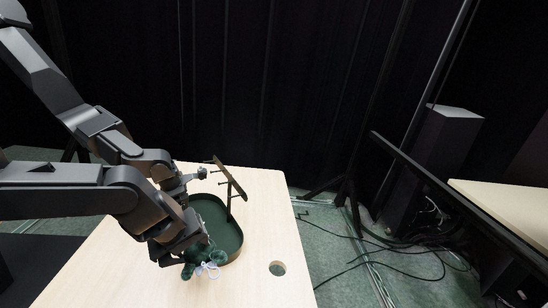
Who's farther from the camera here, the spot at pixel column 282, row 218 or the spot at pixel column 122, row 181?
The spot at pixel column 282, row 218.
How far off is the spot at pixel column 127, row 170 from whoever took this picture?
Roughly 36.5 cm.
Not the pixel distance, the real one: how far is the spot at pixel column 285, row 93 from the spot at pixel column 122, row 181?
Roughly 159.7 cm.
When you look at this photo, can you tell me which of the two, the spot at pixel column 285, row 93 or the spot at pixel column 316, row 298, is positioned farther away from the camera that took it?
The spot at pixel column 285, row 93.
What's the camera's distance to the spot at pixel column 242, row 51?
Roughly 177.8 cm.
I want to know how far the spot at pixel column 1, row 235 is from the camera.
Roughly 101.3 cm.
